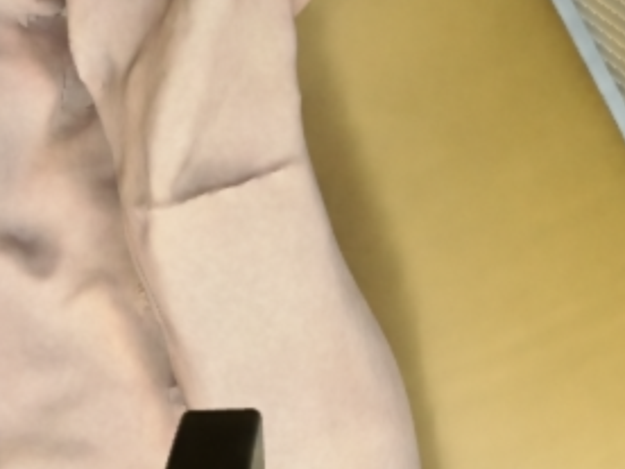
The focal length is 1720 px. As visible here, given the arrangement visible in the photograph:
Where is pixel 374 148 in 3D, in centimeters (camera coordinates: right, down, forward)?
(1.7, -2.3, 46.0)

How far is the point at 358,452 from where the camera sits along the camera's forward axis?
0.401 m

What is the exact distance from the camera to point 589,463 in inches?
19.35

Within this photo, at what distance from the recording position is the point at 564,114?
45.9 centimetres

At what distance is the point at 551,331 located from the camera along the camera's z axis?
1.570 feet

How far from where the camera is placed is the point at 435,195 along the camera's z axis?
1.525 ft

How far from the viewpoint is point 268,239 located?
1.260ft

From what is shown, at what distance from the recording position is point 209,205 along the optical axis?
0.380m

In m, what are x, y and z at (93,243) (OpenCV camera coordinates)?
(-0.051, 0.002, 0.405)

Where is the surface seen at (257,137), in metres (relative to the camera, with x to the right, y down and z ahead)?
(-0.012, -0.022, 0.386)

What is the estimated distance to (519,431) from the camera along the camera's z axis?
0.487m

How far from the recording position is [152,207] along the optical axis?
378 millimetres
